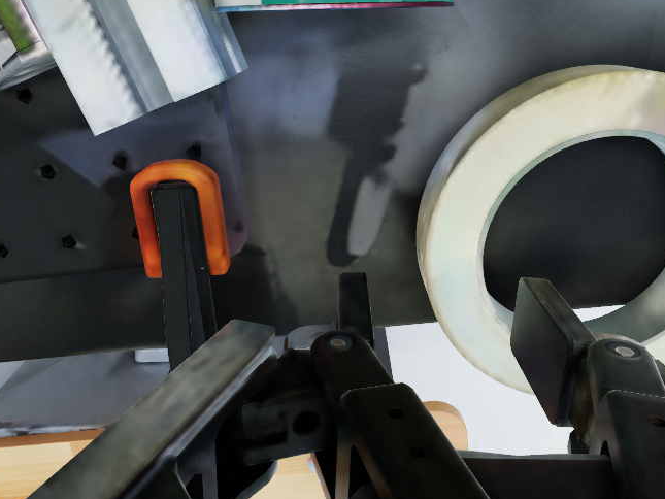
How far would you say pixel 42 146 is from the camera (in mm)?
205

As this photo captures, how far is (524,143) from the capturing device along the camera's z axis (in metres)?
0.191

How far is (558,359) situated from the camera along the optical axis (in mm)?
136

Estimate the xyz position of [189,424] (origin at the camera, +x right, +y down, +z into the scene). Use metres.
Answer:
(-0.022, 0.027, 0.093)

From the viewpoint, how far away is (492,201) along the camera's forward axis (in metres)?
0.197

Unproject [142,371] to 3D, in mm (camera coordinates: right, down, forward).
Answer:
(-166, 107, 535)

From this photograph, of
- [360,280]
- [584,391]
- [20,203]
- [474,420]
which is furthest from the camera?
[474,420]

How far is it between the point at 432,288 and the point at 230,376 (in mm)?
117

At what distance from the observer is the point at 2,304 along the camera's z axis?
0.238m

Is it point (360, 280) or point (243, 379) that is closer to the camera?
point (243, 379)

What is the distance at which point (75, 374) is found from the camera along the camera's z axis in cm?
53.4

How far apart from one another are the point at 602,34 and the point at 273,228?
12.7 cm

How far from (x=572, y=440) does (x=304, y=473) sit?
1.169 feet

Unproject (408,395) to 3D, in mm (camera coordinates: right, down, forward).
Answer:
(12, 23, 98)

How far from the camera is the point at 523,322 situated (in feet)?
0.528

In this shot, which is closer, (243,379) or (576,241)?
(243,379)

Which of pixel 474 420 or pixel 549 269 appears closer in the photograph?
pixel 549 269

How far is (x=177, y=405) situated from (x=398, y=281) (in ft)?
0.487

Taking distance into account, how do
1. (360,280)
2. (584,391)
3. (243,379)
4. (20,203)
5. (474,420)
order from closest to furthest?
1. (243,379)
2. (584,391)
3. (360,280)
4. (20,203)
5. (474,420)

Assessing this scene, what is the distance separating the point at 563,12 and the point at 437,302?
0.332 feet

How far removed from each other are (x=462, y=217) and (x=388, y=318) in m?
0.058

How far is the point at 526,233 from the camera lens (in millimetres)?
227

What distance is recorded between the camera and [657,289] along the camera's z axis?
0.228m
